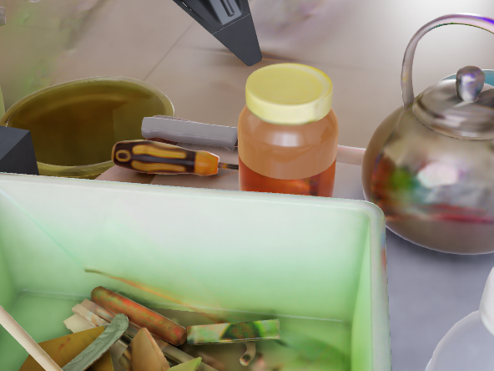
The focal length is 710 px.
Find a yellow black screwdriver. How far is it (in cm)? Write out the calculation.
Pixel: (148, 153)
Edge pixels: (173, 173), (177, 146)
Apparent span = √((177 - 173)² + (173 - 146)²) = 27 px
Actual span ≈ 2.8 cm
Depth = focal length · actual span / apparent span = 710 · 2.8 / 27 = 73.6 cm
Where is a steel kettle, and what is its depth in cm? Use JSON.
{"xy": [440, 176], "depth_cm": 59.4}
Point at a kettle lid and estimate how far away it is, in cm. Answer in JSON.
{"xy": [446, 112], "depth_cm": 60.3}
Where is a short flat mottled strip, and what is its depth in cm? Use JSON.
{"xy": [238, 332], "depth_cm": 53.5}
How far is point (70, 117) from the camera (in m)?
1.318
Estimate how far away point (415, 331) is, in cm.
55.8
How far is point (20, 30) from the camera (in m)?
2.116
